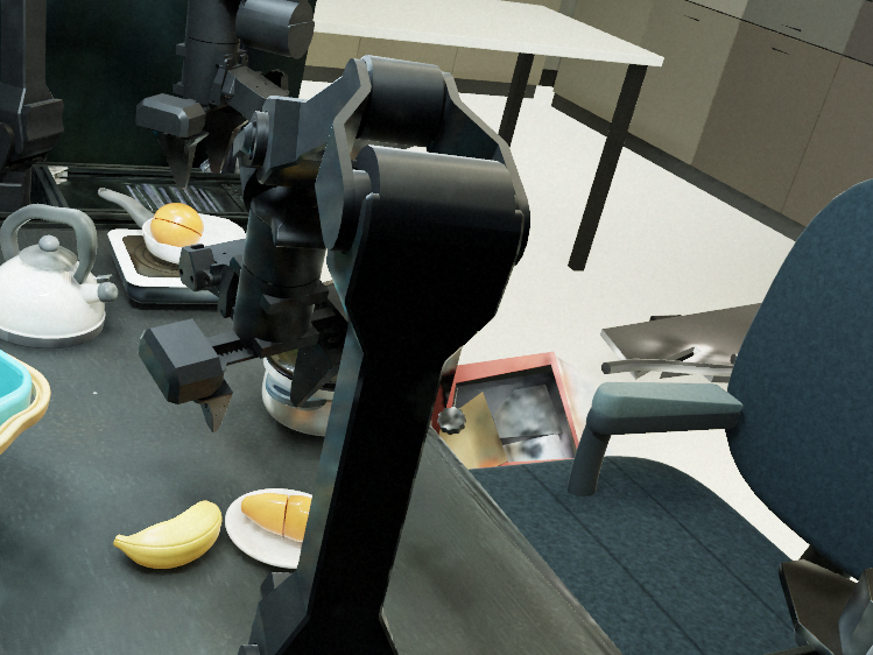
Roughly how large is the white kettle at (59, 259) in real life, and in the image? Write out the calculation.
Real size ≈ 14.1 cm
Endpoints: (34, 347), (74, 208)
Apparent size = √((74 − 34)² + (347 − 208)²) = 145 px
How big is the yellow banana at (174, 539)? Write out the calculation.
Real size ≈ 7.6 cm
Endpoints: (131, 558), (221, 521)
Apparent size = √((221 − 131)² + (558 − 521)²) = 97 px
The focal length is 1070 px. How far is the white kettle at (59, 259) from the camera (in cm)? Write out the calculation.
Depth = focal length × real size ÷ apparent size = 1070 × 14.1 ÷ 145 = 104.0 cm
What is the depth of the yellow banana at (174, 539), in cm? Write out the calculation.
Depth = focal length × real size ÷ apparent size = 1070 × 7.6 ÷ 97 = 83.8 cm
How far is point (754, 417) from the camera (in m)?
1.51
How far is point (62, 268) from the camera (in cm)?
105.5
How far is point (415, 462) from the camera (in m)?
0.50
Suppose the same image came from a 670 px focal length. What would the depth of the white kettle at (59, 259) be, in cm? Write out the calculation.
Depth = focal length × real size ÷ apparent size = 670 × 14.1 ÷ 145 = 65.2 cm
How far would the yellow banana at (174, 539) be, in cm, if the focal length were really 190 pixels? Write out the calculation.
Depth = focal length × real size ÷ apparent size = 190 × 7.6 ÷ 97 = 14.9 cm
